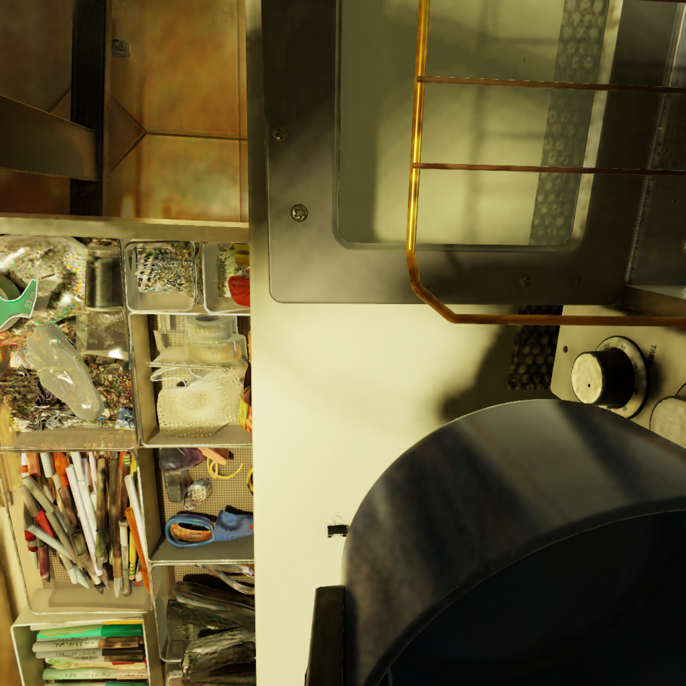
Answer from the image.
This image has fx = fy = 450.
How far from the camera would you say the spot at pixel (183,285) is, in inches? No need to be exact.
18
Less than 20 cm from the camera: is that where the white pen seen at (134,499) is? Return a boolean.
false
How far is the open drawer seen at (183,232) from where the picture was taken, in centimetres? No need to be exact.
36
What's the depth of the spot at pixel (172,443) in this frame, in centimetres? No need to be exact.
50
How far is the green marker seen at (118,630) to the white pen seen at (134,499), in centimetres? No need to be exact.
20
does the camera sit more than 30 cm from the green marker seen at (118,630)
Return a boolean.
true
